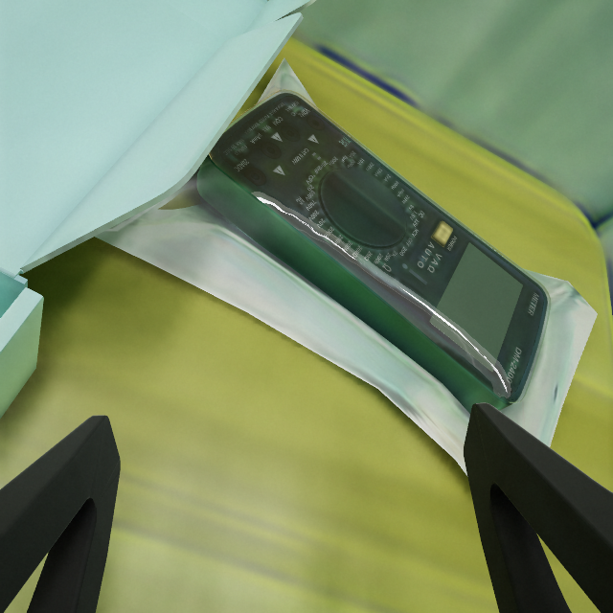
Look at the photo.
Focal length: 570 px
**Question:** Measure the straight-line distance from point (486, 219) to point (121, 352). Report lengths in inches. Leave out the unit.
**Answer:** 8.8

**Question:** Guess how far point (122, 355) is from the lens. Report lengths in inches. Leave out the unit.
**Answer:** 7.8

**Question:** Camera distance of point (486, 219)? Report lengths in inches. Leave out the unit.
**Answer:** 13.0

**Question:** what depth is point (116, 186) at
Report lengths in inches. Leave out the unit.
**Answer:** 6.2

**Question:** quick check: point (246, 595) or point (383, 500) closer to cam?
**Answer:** point (246, 595)

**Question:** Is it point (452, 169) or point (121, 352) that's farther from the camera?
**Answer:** point (452, 169)

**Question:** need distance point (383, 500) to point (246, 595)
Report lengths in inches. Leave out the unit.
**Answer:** 2.5

